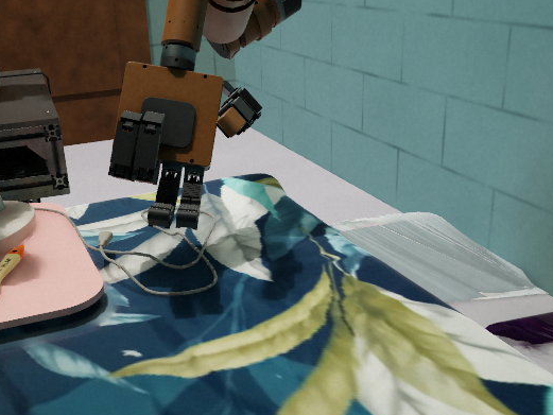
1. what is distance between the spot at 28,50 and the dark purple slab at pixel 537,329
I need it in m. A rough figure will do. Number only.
1.9
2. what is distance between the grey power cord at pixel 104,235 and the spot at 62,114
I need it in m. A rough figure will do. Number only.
1.7
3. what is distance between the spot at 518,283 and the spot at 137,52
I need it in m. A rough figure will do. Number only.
1.7
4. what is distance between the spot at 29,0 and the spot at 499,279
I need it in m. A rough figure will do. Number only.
1.8
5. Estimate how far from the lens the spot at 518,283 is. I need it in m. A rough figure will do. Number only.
1.4
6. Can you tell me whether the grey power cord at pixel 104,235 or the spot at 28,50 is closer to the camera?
grey power cord at pixel 104,235
